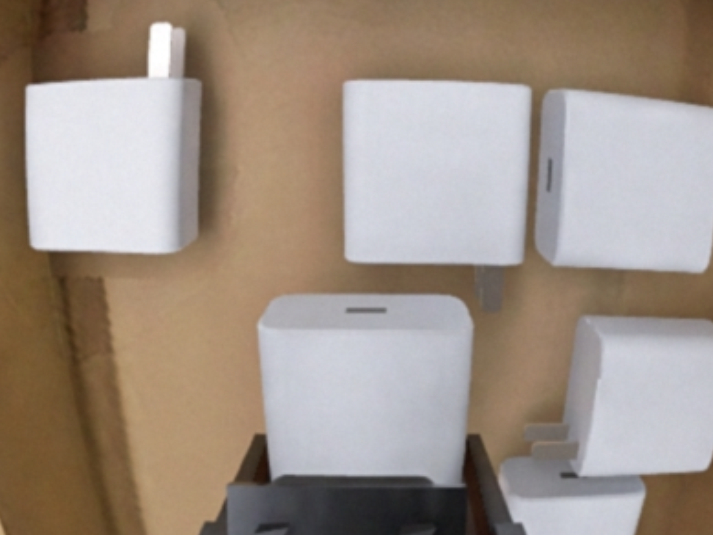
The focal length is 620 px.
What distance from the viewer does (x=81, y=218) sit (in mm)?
168

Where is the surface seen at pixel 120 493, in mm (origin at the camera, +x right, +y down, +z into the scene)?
(-96, 88, 224)

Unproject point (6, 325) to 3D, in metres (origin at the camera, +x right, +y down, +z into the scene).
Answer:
(-0.108, 0.015, 0.170)

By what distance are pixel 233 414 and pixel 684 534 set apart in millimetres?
184

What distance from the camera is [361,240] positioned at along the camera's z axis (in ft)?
0.549

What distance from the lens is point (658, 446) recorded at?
179mm

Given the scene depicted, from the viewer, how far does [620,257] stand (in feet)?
0.542

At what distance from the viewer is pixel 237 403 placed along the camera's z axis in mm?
211

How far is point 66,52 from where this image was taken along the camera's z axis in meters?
0.183

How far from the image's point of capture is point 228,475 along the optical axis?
21.9 cm

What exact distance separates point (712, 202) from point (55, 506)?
23.5cm

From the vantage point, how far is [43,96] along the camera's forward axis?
159mm

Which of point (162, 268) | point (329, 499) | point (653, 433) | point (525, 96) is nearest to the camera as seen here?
point (329, 499)

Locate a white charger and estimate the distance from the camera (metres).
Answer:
(457,162), 0.161 metres

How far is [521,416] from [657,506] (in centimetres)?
7.7

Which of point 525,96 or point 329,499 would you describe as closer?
point 329,499

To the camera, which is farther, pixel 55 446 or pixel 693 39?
pixel 55 446

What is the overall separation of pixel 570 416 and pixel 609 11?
5.33 inches
